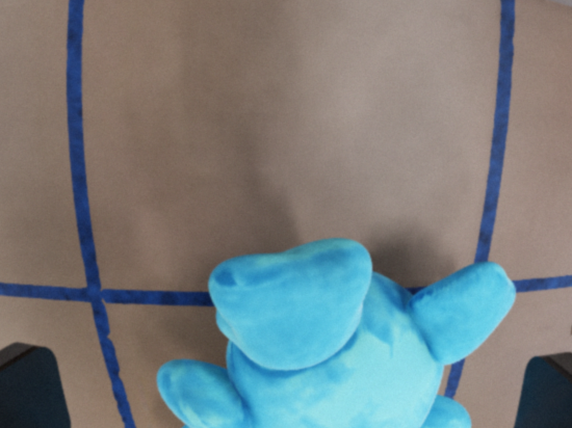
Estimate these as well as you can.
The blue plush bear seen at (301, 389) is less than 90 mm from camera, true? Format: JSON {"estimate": false}
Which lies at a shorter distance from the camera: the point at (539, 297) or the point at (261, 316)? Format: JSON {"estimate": "point at (261, 316)"}
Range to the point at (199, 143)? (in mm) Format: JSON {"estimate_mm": 212}
